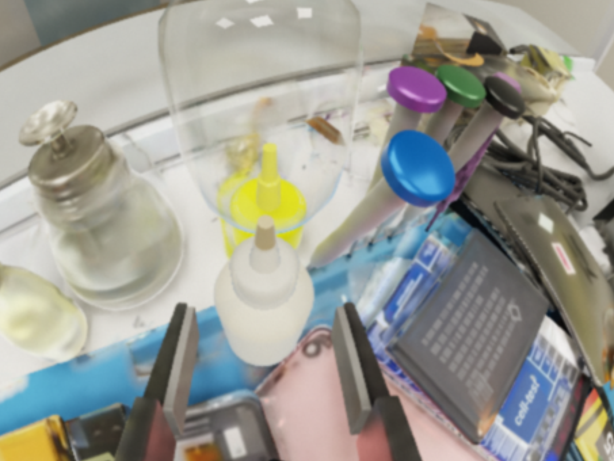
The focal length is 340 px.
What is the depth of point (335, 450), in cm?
13.6
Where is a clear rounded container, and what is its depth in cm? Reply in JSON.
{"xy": [263, 61], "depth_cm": 7.8}
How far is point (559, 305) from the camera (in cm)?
13.8
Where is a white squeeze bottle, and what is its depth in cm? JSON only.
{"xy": [278, 326], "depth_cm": 10.8}
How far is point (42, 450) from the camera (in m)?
0.109
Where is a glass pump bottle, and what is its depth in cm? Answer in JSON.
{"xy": [147, 246], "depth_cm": 15.2}
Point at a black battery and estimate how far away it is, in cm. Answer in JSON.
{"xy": [460, 332], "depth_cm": 14.1}
